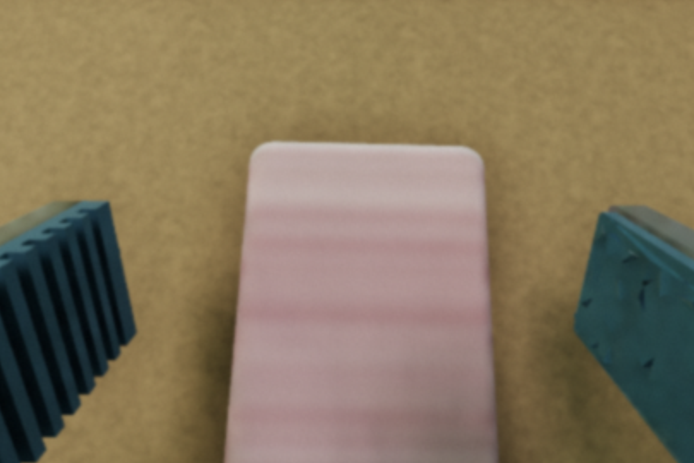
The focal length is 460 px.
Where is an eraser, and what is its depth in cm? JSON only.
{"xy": [329, 268], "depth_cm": 9.6}
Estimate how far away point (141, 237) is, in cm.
12.4
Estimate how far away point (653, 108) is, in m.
0.14
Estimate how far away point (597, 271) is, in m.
0.07
